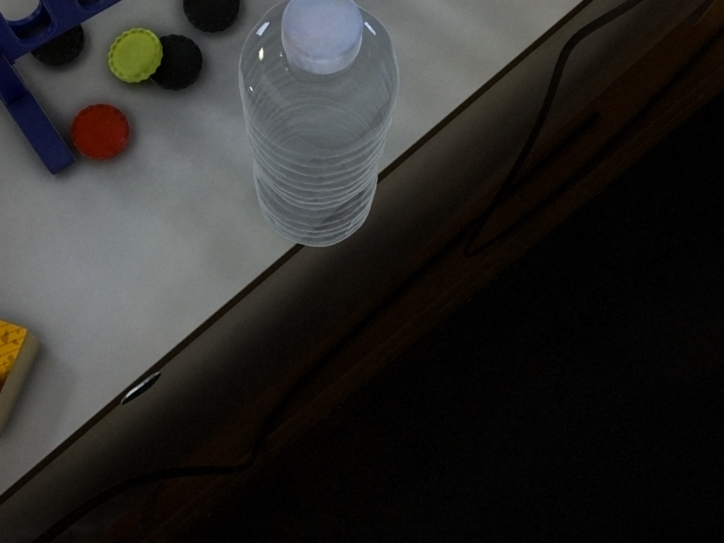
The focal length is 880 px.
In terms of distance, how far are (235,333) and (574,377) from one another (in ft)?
2.07

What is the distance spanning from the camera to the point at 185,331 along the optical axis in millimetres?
472

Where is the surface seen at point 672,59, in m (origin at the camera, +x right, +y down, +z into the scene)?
(0.431, -0.295, 1.222)

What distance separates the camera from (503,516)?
106.3cm

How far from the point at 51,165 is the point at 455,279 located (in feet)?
2.34

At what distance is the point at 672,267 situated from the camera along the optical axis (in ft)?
3.77

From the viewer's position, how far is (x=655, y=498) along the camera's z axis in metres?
1.08

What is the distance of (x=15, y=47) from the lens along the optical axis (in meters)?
0.44

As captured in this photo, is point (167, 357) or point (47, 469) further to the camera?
point (47, 469)

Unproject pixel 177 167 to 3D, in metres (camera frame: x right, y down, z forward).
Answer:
(-0.104, -0.058, 0.494)

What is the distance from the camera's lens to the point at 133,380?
0.47 meters

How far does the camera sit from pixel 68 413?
459mm

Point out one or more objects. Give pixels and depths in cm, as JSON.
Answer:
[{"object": "dark cord", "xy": [522, 155], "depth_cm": 67.7}, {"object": "yellow chip", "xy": [135, 50], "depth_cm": 49.9}, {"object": "red chip", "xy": [97, 123], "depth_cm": 49.2}]

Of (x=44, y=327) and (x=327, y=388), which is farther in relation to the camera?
(x=327, y=388)

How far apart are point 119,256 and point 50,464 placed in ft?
0.42

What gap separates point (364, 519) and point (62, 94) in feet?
2.30

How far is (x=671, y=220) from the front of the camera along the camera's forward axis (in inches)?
45.88

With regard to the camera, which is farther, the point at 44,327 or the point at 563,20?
the point at 563,20
